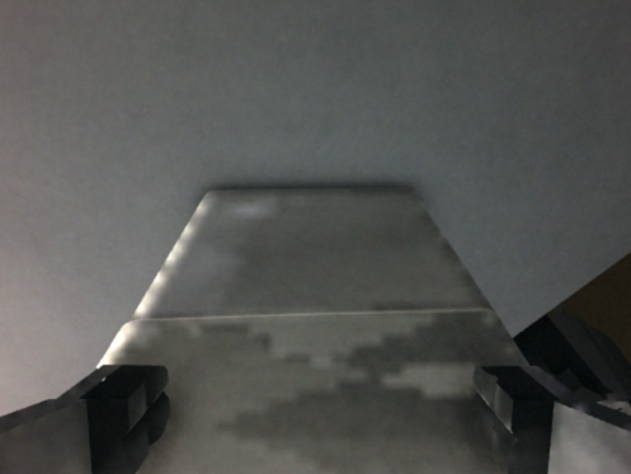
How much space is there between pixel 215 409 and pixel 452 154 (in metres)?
0.20

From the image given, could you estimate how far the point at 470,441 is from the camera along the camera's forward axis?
85 mm

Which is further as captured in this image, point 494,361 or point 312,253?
point 312,253

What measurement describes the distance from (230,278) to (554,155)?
219 millimetres

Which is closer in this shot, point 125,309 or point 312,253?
point 312,253

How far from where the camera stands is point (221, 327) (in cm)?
12.0

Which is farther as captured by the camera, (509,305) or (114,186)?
(509,305)

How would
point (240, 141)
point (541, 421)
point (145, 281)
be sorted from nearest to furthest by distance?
point (541, 421) → point (240, 141) → point (145, 281)

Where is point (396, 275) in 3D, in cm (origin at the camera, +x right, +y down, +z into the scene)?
(3.6, 1.7, 14.5)

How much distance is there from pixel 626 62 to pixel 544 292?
178 millimetres

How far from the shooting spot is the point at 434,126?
0.671ft

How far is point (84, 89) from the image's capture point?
7.53 inches

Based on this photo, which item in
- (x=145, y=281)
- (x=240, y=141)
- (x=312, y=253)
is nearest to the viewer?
(x=312, y=253)

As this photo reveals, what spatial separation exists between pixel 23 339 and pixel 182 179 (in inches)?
9.18

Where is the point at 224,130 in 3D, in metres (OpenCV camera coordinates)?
(-0.056, -0.065, 0.204)

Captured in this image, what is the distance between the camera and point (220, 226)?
0.598 feet

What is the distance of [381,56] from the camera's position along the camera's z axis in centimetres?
18.3

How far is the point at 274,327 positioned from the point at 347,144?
0.13m

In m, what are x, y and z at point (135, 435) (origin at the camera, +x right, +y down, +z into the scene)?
(-0.039, 0.043, 0.072)

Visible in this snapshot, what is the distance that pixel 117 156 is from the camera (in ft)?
0.70

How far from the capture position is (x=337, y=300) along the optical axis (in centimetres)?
13.2

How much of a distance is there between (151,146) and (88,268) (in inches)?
4.78

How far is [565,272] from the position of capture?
27.1cm
